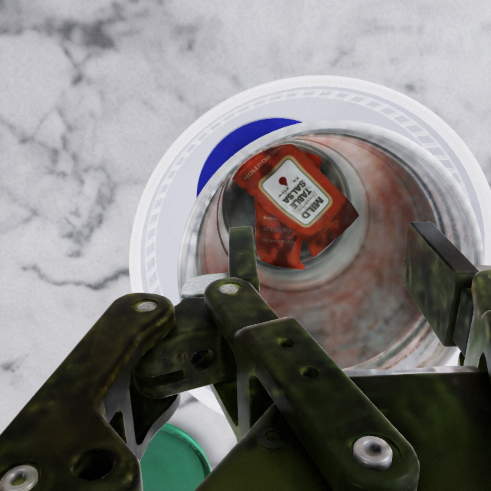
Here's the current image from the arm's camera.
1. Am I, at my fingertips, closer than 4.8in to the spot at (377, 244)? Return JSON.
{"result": true}
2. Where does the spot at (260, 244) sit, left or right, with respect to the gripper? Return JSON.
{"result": "left"}
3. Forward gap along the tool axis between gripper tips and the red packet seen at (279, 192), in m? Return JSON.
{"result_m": 0.097}
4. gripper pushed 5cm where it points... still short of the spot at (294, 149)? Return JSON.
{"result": true}
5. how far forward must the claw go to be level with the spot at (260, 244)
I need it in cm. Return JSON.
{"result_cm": 10.2}
